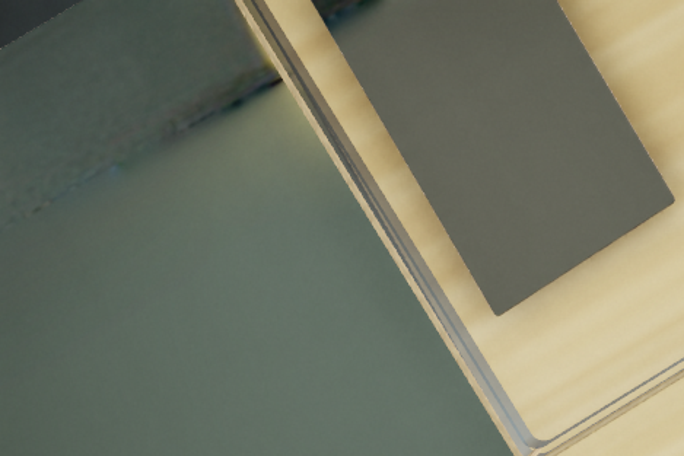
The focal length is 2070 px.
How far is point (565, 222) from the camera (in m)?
0.399
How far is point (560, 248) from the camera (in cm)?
39.9
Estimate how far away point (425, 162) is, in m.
0.402
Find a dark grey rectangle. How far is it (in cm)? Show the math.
Position in the image: (514, 67)
Endpoints: (404, 159), (587, 52)
Span in the image = sqrt((587 - 404)^2 + (159 - 52)^2) = 212 px
True span ≈ 4.1 cm
Depth = focal length * true span / span in the image = 2070 * 4.1 / 212 = 40.0 cm
